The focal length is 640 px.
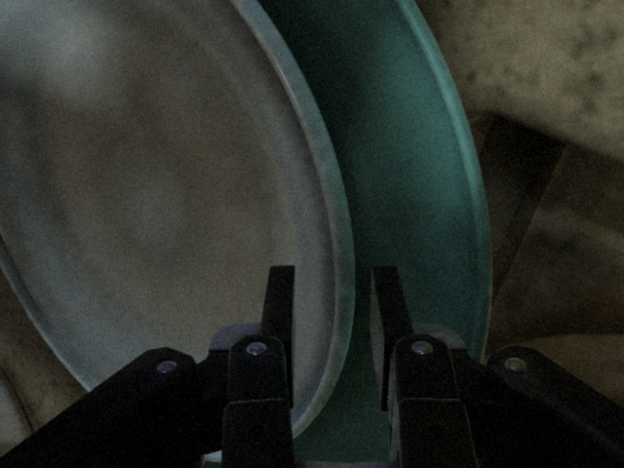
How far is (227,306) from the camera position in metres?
0.26

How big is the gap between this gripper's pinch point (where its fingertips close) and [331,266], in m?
0.01

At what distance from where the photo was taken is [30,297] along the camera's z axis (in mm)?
327

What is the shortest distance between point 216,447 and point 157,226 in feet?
0.47

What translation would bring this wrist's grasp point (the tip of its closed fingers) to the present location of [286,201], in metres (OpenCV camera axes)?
(-0.014, -0.028, 0.021)

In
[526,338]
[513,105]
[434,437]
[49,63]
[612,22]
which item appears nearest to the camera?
[434,437]

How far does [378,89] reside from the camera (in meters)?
0.18

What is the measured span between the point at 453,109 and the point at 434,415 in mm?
77

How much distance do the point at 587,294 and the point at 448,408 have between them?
0.26 m

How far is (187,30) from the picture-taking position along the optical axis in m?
0.21

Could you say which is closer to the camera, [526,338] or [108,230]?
[108,230]

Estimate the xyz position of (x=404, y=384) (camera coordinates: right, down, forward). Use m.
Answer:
(0.018, 0.029, 0.124)

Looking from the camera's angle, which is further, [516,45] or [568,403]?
[516,45]

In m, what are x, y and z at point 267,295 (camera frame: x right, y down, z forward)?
(-0.011, 0.016, 0.161)

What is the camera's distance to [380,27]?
0.554 feet

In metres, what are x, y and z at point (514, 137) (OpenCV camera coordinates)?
(0.083, -0.039, 0.262)

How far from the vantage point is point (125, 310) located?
30.3 centimetres

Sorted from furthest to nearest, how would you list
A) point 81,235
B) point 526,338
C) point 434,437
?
point 526,338 → point 81,235 → point 434,437

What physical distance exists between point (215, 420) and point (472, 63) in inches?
4.36

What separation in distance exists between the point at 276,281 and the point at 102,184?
0.14m

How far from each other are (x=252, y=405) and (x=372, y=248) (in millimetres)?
101

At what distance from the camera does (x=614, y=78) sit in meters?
0.15

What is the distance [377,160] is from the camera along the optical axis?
0.19 m

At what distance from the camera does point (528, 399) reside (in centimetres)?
12.3

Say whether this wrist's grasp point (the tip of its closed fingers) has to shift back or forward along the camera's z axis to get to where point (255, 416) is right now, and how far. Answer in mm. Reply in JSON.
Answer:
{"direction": "back", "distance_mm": 72}

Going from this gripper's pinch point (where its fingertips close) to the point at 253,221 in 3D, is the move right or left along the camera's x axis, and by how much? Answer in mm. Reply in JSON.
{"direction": "left", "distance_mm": 27}
